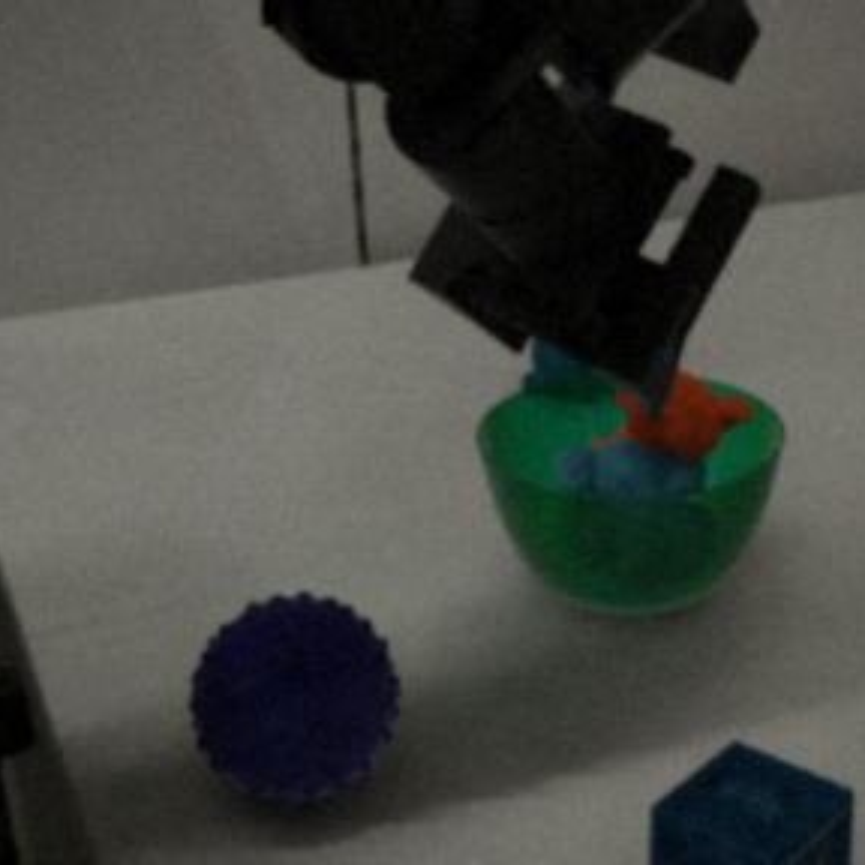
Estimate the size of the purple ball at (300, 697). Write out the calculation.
Actual size ≈ 8.3 cm
Endpoints: (189, 710), (398, 686)
Size in the image = √((398 - 189)² + (710 - 686)²) = 210 px
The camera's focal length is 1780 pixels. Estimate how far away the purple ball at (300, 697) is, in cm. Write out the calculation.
Depth = focal length × actual size / size in the image = 1780 × 8.3 / 210 = 70.4 cm
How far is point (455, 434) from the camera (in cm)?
106.7
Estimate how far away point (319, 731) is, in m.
0.692
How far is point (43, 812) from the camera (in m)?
1.408
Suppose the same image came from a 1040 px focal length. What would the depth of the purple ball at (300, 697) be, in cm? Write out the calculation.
Depth = focal length × actual size / size in the image = 1040 × 8.3 / 210 = 41.1 cm
